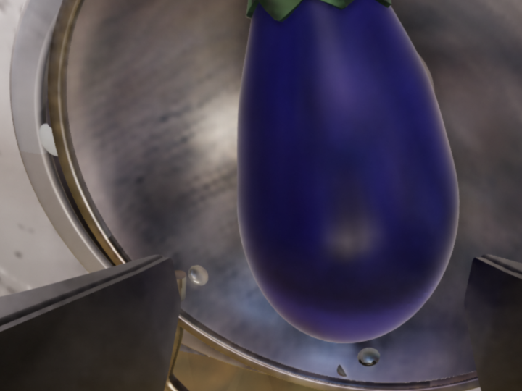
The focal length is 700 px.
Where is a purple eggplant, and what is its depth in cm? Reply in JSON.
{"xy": [323, 64], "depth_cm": 10.0}
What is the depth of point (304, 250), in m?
0.107
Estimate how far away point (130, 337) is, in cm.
8.5
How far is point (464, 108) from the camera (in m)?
0.132
